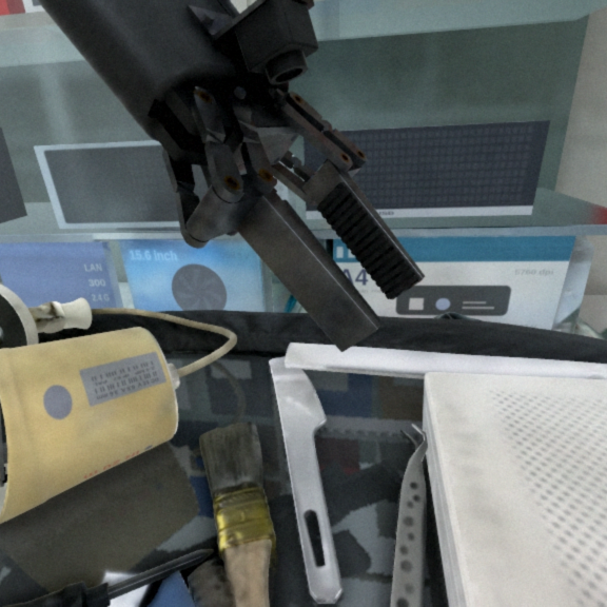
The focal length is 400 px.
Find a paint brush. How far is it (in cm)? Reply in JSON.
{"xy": [239, 446], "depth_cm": 18.0}
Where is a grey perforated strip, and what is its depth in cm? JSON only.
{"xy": [414, 521], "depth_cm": 14.8}
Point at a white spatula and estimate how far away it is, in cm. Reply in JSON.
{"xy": [304, 402], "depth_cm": 22.5}
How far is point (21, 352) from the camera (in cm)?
16.4
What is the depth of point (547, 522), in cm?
12.2
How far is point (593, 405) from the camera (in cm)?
16.9
